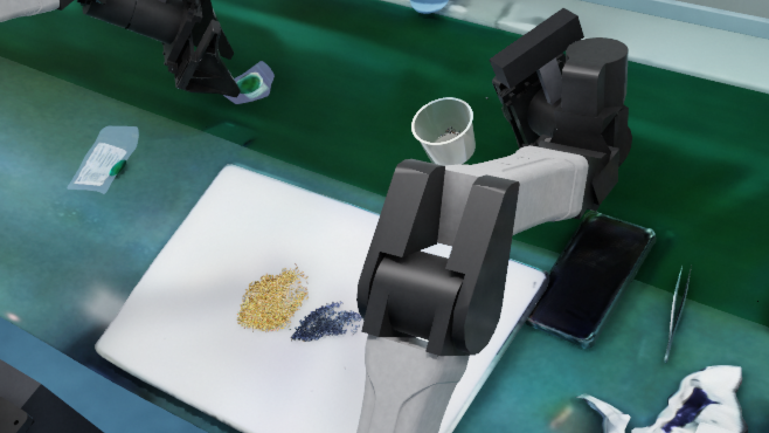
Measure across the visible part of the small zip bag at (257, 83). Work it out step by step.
Physical size ≈ 6.9 cm
Edges: (231, 101), (273, 73)
Apparent size = √((273 − 231)² + (101 − 73)²) = 50 px
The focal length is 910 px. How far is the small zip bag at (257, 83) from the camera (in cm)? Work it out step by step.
Depth = focal length × physical size / apparent size = 910 × 6.9 / 50 = 125.6 cm
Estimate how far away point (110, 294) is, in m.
1.101
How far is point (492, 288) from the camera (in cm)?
65.3
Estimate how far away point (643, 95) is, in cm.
106.2
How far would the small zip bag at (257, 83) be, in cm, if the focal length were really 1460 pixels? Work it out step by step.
Depth = focal length × physical size / apparent size = 1460 × 6.9 / 50 = 201.5 cm
